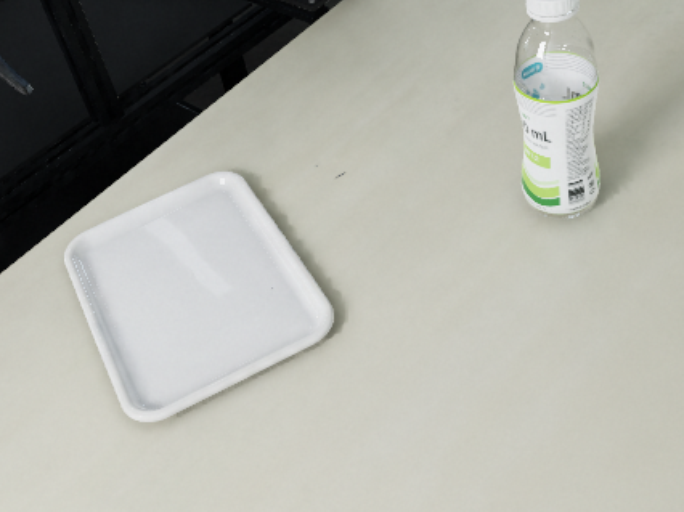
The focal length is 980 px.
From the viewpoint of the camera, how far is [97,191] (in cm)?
139.7

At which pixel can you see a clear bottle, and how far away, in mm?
[541, 77], 785 mm

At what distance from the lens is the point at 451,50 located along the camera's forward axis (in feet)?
3.644

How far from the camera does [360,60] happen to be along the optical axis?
1.129m

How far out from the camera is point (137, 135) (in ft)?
4.836

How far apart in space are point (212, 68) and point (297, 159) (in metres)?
0.273

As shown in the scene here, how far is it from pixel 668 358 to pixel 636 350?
0.024 meters

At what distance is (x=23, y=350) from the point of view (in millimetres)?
904

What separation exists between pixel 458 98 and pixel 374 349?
33.9 cm

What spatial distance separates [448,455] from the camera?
75.7 centimetres

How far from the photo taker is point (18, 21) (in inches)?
53.20

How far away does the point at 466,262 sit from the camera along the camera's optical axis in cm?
88.6

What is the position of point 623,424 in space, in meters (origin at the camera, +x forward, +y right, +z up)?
(0.750, 0.207, -0.122)

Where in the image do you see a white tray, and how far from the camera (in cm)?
(171,297), 91.3 cm

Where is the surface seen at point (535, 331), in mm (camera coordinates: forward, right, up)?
(821, 158, -60)

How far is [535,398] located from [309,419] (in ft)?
0.583
